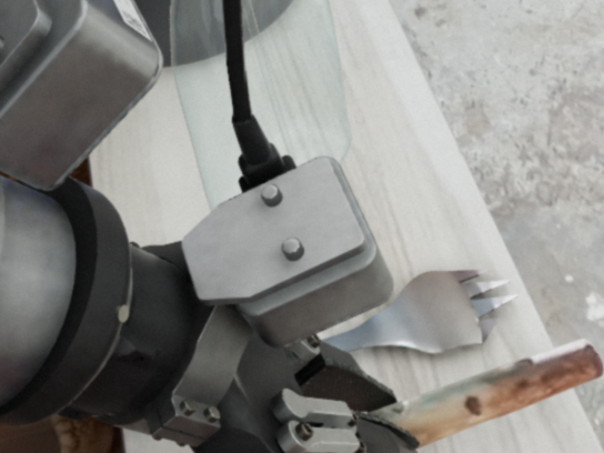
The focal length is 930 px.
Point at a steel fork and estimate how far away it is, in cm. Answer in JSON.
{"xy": [434, 326], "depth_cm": 44.4}
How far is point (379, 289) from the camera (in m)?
0.257
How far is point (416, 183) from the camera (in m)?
0.511
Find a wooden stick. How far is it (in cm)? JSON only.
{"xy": [443, 409], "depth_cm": 37.4}
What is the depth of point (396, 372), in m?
0.446
